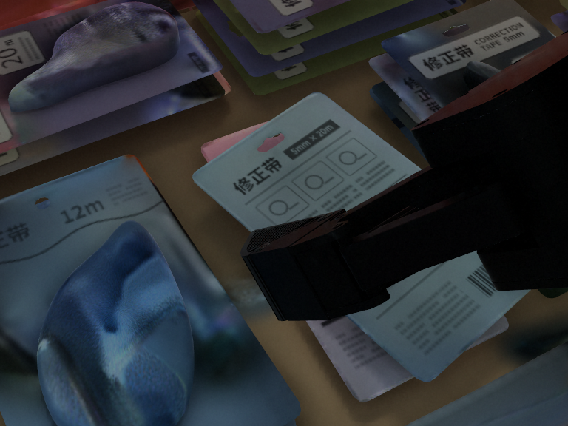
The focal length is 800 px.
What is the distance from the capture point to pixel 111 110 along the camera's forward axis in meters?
0.40

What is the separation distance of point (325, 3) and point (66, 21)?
14.5cm

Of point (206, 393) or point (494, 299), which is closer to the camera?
point (206, 393)

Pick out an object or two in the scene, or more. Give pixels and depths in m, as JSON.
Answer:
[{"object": "blue pack", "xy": [27, 279], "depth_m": 0.342}]

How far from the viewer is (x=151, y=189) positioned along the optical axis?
37.7 centimetres

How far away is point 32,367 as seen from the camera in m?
0.32

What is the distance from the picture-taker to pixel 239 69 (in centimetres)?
47.0

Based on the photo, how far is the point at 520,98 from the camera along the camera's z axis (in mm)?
195

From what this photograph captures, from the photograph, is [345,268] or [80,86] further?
[80,86]

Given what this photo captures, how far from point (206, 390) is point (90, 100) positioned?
0.17m

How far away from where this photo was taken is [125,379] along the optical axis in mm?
301

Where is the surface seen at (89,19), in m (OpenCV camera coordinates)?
(-0.104, -0.103, 0.426)

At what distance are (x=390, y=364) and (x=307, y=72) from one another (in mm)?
200

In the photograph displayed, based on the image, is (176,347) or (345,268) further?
(176,347)

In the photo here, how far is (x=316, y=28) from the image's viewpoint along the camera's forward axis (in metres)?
0.45

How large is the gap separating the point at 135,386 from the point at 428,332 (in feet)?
0.40

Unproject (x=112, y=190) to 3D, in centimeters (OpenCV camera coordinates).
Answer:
(-8.0, -1.1, 37.6)

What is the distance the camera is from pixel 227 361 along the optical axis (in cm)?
32.0
